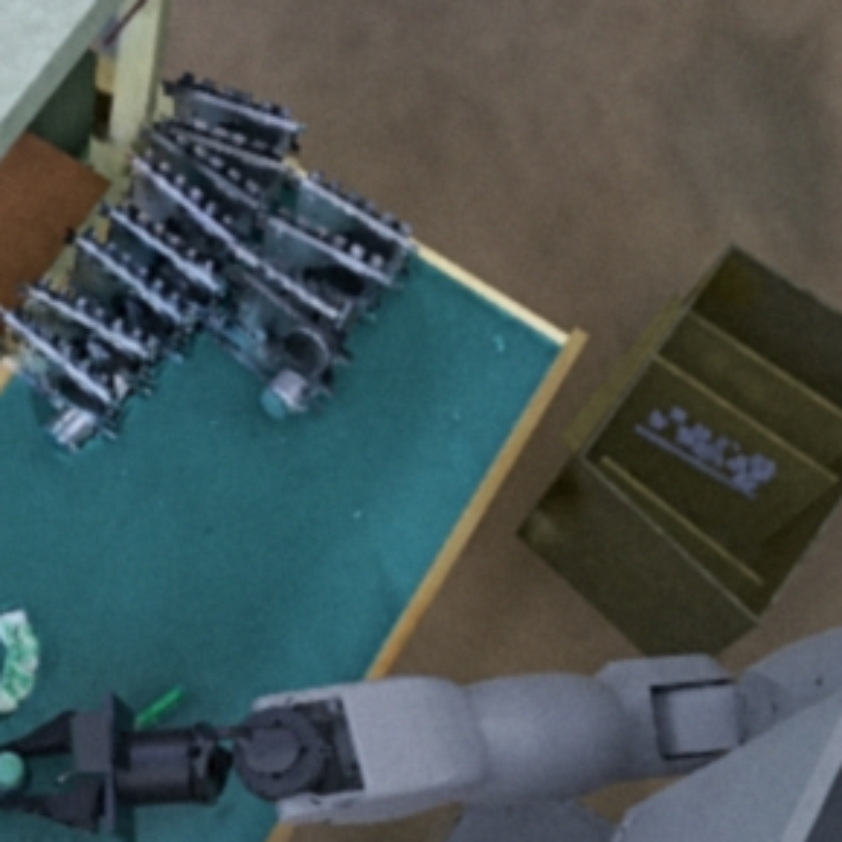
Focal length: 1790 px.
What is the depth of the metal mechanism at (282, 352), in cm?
147.6
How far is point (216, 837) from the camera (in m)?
1.396
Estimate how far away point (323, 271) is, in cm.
148.0
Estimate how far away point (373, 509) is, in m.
1.497
